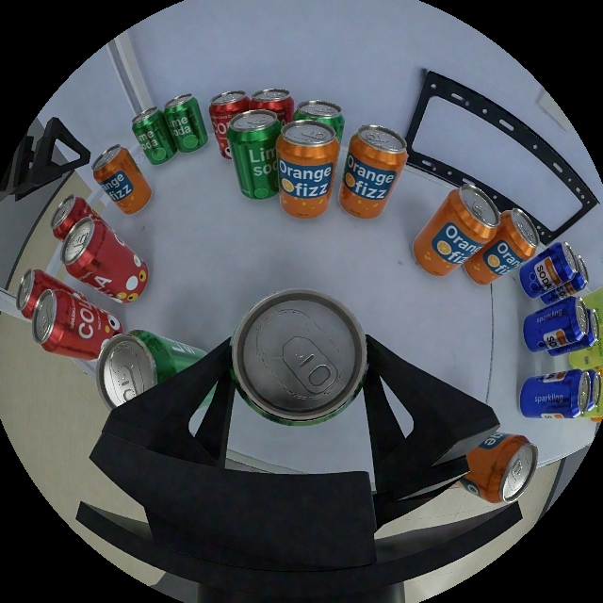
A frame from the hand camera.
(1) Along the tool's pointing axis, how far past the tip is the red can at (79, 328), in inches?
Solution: 0.8
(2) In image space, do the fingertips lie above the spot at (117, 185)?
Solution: no
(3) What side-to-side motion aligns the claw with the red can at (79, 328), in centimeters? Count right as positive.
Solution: -21.4
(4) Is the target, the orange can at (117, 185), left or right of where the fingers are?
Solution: left
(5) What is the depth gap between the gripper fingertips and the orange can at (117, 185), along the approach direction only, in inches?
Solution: 7.3
